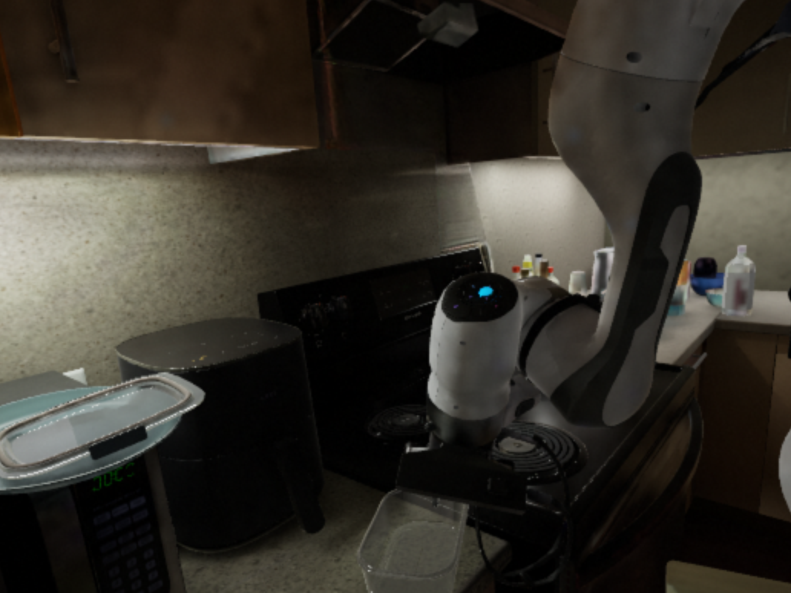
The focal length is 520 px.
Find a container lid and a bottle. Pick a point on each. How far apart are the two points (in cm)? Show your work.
Container lid: at (121, 417), depth ~ 55.5 cm
Bottle: at (741, 267), depth ~ 188.6 cm
Difference in the image plane ~ 155.8 cm
Depth difference = 188.6 - 55.5 = 133.1 cm
Straight-line distance = sqrt(difference in the image plane**2 + depth difference**2) = sqrt(155.8**2 + 133.1**2) = 204.9 cm
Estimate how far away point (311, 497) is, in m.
0.784
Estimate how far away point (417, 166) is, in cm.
147.9
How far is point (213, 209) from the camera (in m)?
1.012
